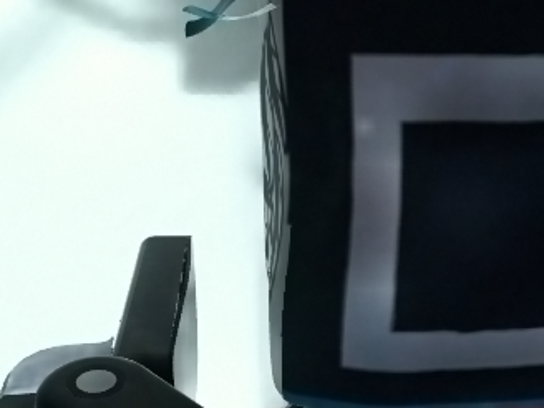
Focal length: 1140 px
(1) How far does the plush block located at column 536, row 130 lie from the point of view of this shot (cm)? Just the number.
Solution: 18.0
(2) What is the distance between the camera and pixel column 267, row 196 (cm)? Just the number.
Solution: 22.0
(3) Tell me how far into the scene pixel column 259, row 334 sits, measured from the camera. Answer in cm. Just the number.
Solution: 28.5
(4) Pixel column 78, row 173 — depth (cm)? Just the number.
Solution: 26.8
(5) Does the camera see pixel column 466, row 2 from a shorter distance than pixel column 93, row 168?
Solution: yep
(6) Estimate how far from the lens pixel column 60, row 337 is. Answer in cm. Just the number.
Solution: 28.5
